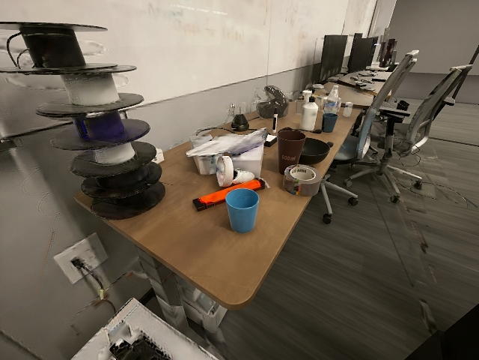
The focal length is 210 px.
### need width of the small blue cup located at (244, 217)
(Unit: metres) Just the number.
0.067

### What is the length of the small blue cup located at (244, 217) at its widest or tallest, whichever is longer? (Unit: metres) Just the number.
0.106

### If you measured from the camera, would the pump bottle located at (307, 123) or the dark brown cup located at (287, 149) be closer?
dark brown cup

